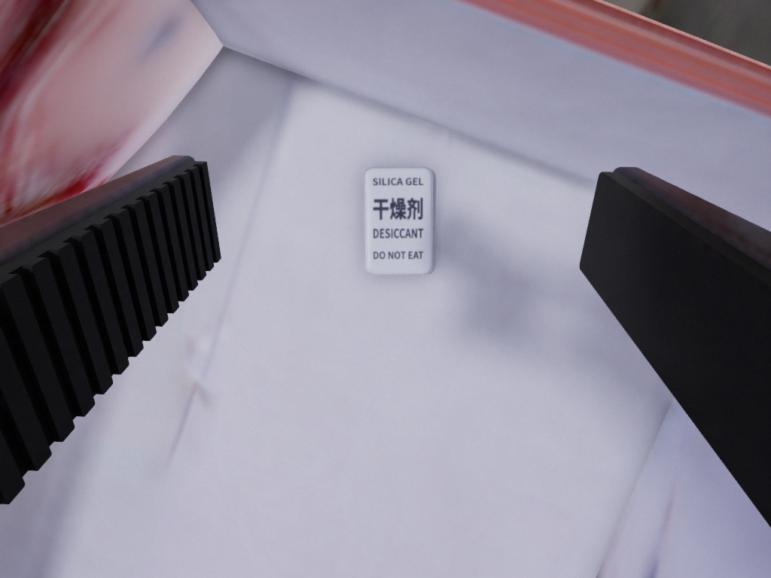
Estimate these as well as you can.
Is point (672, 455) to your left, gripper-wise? no
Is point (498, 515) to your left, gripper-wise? no
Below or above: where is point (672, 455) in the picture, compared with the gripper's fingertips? below
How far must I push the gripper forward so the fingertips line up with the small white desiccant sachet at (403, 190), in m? 0.090
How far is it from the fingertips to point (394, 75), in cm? 7.4
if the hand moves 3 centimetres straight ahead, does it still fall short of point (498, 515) yes
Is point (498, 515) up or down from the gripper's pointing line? down
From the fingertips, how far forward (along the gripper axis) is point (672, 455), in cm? 4.6
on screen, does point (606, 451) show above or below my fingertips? below
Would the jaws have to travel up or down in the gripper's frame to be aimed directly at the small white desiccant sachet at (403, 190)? down
